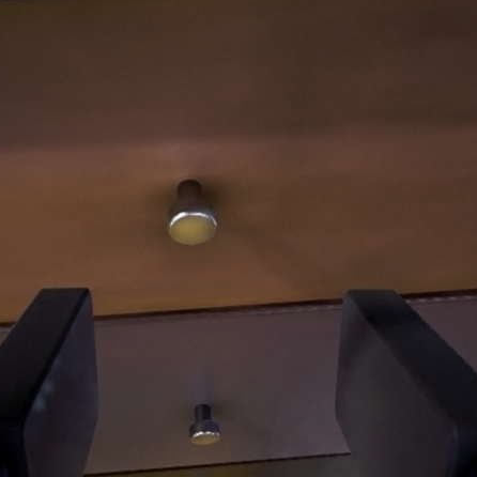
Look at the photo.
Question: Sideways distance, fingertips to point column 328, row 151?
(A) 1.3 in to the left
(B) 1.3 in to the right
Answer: (B) 1.3 in to the right

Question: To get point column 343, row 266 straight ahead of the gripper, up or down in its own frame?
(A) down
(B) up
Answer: (A) down

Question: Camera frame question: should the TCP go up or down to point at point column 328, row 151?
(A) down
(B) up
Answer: (B) up

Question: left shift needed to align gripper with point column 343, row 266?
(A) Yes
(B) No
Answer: (B) No

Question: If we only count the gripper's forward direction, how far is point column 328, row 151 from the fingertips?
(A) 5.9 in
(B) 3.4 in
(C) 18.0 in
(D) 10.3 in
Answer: (B) 3.4 in

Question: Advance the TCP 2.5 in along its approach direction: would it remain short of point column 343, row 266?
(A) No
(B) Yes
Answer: (B) Yes

